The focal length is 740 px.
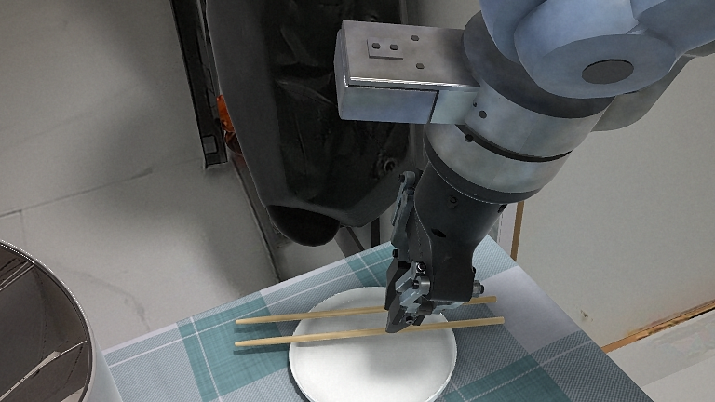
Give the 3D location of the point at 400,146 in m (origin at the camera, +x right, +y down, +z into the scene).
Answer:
(0.044, -0.055, 0.746)

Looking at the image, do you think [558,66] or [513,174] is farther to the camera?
[513,174]

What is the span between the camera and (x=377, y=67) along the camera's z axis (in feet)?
1.05

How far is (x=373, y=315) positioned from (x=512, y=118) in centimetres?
28.8

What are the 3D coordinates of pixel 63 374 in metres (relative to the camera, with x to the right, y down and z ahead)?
(-0.170, 0.100, 0.428)

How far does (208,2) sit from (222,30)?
2.04 inches

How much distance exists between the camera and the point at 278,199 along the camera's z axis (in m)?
0.81

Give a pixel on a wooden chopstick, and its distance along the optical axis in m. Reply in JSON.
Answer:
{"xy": [378, 310], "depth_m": 0.563}

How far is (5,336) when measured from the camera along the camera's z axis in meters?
0.43

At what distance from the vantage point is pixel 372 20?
26.50 inches

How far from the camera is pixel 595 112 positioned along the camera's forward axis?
325 millimetres

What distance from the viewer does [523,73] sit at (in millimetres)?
335

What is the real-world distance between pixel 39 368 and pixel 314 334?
0.647 feet

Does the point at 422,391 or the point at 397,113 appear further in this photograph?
the point at 422,391

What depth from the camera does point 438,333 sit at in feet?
1.83

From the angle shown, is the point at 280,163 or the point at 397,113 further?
the point at 280,163

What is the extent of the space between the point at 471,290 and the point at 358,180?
0.35 m

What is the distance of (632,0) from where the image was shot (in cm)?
25.6
